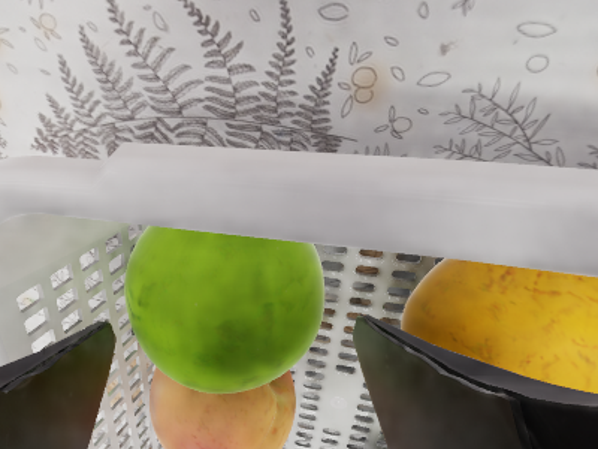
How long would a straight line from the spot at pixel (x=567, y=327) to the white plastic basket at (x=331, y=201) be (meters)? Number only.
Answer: 0.097
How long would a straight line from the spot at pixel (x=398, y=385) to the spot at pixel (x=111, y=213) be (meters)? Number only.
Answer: 0.091
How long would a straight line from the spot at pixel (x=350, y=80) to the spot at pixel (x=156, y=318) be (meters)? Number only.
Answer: 0.118
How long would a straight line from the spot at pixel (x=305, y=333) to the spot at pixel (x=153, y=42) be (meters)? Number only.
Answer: 0.135
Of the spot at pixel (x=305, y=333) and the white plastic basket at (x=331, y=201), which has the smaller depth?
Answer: white plastic basket at (x=331, y=201)
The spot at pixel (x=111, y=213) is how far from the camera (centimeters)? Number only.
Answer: 7.6
